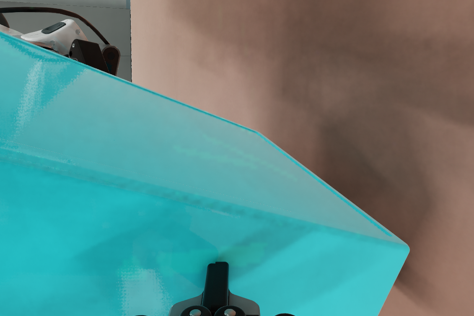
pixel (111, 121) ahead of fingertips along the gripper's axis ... 5 cm
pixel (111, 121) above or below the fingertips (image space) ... Above
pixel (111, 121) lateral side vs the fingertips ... Left
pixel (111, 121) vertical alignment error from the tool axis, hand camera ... Up 7 cm
